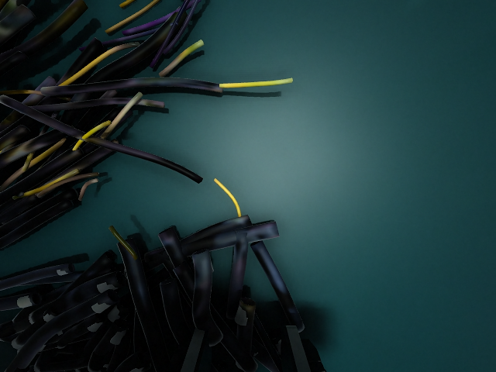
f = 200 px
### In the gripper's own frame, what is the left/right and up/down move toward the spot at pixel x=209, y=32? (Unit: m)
0.018 left; 0.152 up

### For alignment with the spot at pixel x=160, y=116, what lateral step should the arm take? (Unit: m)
0.044 left

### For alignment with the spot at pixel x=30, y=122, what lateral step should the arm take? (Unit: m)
0.105 left

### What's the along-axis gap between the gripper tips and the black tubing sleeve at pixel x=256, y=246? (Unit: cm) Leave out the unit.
1.9

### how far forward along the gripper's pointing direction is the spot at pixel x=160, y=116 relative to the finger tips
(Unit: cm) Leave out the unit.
2.3

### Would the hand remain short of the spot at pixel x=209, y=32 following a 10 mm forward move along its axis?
Yes.

